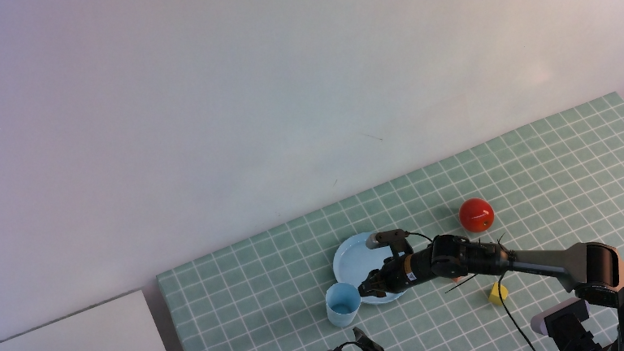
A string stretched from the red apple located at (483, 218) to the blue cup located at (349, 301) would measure 0.4 m.
